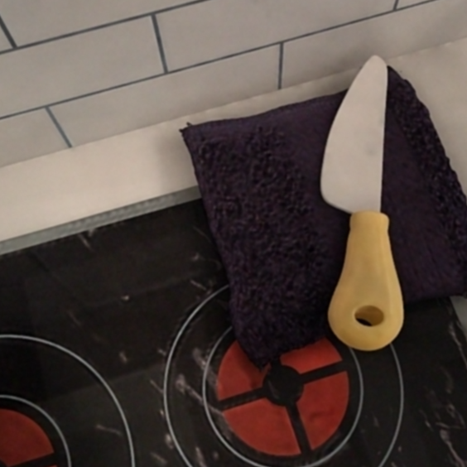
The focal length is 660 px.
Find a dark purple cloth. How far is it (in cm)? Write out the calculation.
Location: (282, 204)
Opposite edges: (264, 112), (313, 344)
Size in pixels = √((313 − 264)² + (344 − 112)²) = 237 px
True size ≈ 9.9 cm
Depth = focal length × true size ÷ size in pixels = 660 × 9.9 ÷ 237 = 27.6 cm
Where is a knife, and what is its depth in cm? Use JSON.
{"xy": [362, 159], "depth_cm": 26.9}
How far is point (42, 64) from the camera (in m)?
0.241
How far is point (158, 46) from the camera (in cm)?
25.2
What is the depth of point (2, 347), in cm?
26.0
